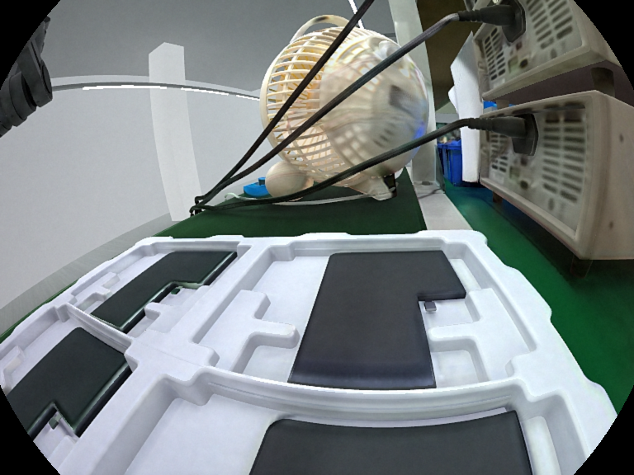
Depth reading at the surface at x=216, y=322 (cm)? 8.7 cm.
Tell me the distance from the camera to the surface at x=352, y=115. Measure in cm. 19.8 cm.
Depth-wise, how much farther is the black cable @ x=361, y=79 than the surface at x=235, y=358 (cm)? 8.9 cm.
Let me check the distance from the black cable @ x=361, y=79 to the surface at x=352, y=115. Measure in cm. 4.2 cm.
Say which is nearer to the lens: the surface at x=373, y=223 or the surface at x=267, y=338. The surface at x=267, y=338.
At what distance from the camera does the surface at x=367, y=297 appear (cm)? 9.7 cm.
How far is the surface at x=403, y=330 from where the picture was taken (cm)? 7.6 cm.
